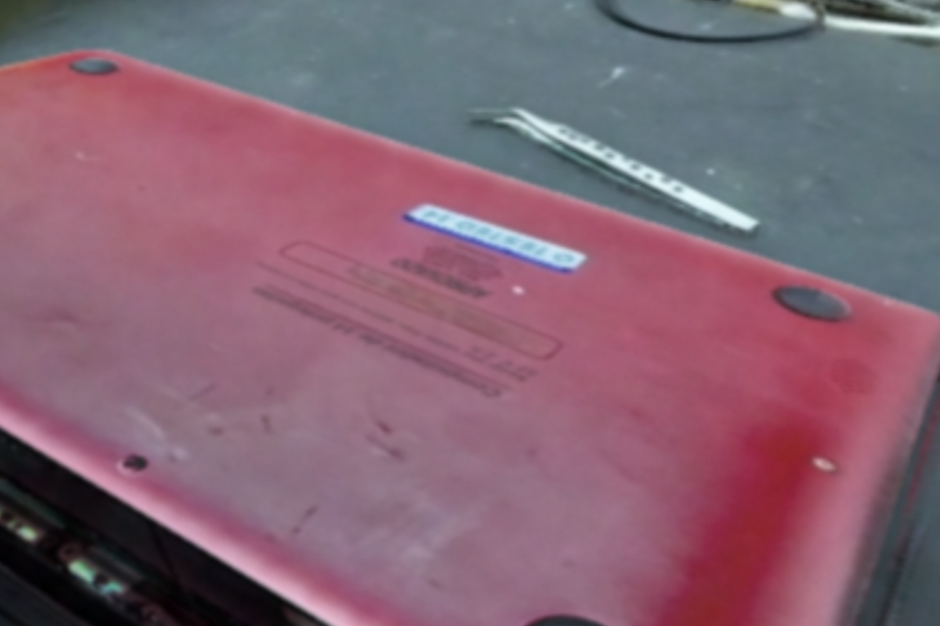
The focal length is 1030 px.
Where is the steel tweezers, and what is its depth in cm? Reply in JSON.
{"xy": [659, 185], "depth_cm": 36.6}
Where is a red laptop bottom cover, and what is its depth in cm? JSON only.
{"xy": [465, 362], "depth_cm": 23.7}
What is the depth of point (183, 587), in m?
0.219
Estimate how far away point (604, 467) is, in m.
0.206
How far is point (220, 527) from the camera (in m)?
0.181
